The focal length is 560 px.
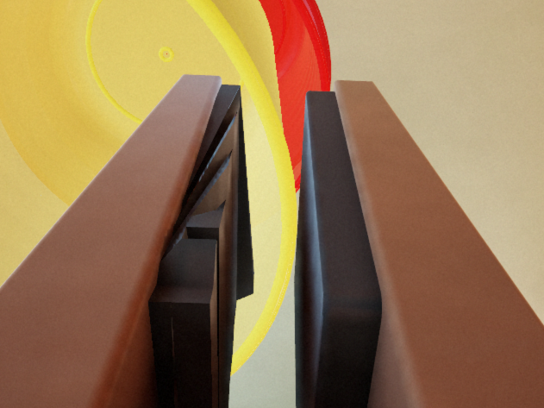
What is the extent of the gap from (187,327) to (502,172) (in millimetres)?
218

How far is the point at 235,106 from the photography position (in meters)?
0.055

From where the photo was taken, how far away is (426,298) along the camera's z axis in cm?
2.8

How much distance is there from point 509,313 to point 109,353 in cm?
1.9

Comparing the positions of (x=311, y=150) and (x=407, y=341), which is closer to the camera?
(x=407, y=341)

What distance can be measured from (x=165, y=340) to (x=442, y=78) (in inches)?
7.84

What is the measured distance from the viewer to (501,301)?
28 mm

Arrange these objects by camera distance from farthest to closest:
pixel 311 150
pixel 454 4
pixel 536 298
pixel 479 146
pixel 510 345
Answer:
pixel 536 298
pixel 479 146
pixel 454 4
pixel 311 150
pixel 510 345

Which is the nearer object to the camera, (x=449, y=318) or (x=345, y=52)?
(x=449, y=318)

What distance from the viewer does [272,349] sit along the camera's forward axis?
28.6 cm

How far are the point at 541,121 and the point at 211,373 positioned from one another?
21.3 centimetres

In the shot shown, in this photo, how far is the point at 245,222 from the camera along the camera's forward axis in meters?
0.065

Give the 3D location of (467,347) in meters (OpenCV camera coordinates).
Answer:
(0.009, 0.006, 0.025)

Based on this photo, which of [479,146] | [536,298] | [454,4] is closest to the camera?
[454,4]

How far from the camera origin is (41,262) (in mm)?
29

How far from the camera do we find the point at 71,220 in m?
0.033

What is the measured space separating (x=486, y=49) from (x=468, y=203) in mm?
63

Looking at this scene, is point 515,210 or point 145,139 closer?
point 145,139

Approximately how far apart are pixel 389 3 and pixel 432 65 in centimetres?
2.8

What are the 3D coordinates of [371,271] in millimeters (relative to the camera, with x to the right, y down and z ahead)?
(5, 4, 31)

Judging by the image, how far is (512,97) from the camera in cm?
20.9

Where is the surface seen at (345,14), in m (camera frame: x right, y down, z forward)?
(0.026, -0.068, 0.202)

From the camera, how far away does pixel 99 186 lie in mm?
37
